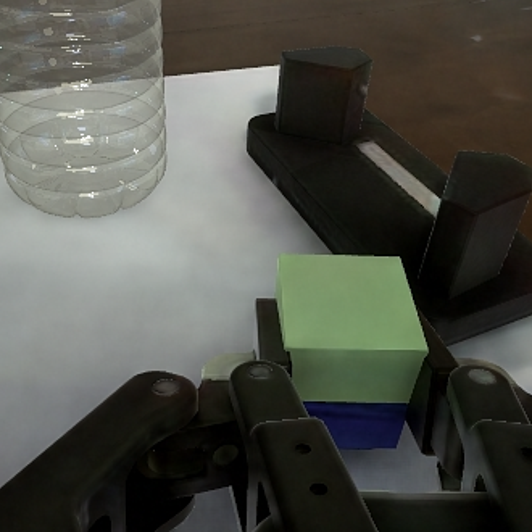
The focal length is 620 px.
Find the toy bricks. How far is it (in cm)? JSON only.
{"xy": [361, 344], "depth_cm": 13.7}
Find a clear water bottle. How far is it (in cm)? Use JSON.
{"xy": [87, 34], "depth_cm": 19.1}
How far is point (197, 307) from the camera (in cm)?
20.5
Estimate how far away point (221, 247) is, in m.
0.230
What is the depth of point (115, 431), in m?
0.102
